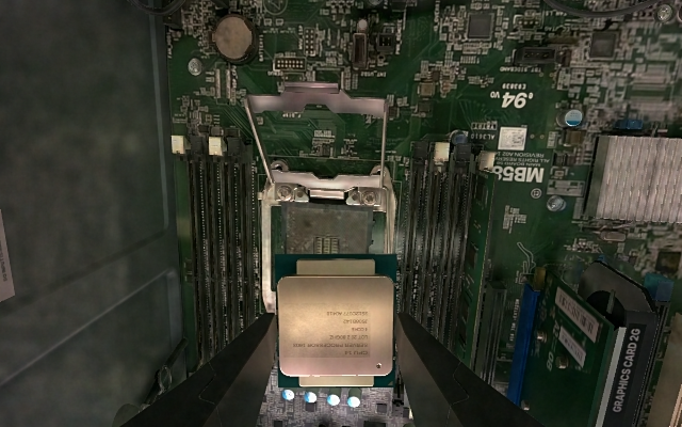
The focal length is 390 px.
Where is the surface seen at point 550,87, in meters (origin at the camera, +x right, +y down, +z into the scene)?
(0.104, -0.063, 0.193)

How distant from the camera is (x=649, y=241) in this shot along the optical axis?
205mm

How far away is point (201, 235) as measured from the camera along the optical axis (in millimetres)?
230

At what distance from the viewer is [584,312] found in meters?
0.161

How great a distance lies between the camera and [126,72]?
7.25 inches

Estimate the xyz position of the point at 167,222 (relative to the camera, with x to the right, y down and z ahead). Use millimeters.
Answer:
(-101, 5, 226)

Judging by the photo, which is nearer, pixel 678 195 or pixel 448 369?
pixel 448 369

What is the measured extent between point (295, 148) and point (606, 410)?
183 mm

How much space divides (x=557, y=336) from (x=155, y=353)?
0.718 feet

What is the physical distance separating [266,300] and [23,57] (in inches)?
6.32

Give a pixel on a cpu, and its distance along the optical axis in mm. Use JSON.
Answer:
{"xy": [340, 310], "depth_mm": 141}

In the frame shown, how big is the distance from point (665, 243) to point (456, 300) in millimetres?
112

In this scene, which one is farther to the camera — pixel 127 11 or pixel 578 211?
pixel 578 211

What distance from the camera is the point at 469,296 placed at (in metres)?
0.202

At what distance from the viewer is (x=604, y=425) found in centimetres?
15.4

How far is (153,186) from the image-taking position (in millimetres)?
212

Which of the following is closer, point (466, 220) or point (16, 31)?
point (16, 31)

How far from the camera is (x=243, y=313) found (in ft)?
0.770
